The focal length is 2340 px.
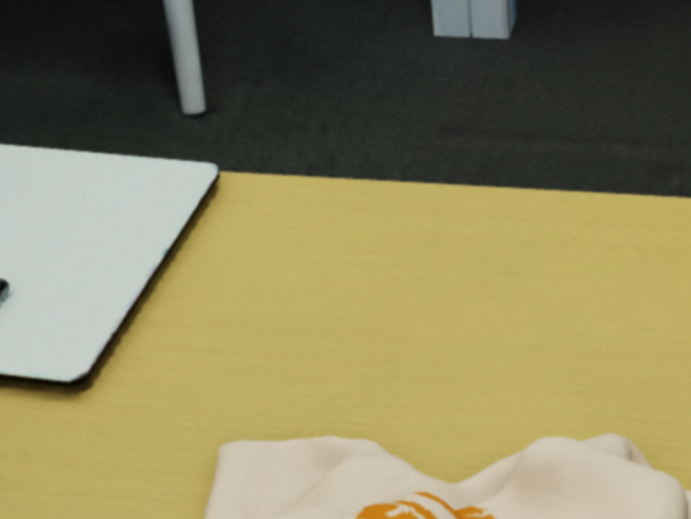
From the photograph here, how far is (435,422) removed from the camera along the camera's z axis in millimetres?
1071

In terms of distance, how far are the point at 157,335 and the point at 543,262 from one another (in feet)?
0.643

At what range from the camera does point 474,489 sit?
39.40 inches

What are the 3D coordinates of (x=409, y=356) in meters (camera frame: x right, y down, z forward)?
(0.030, 0.046, 1.116)

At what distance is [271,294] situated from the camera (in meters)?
1.170

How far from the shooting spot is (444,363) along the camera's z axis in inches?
43.65

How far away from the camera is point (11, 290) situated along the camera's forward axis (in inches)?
46.31

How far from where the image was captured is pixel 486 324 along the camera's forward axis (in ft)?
3.714

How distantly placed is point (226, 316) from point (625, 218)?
213mm

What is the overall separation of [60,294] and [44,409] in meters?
0.082

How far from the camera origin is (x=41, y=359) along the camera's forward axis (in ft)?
3.687

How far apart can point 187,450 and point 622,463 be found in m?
0.223

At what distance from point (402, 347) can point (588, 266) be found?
110 millimetres

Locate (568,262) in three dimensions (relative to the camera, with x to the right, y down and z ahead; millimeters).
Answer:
(112, 1, 1171)

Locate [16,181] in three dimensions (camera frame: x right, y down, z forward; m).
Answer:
(-0.176, -0.042, 1.264)

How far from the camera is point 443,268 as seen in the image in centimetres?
117.6

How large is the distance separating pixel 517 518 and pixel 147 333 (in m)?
0.273

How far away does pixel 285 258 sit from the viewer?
1196 mm
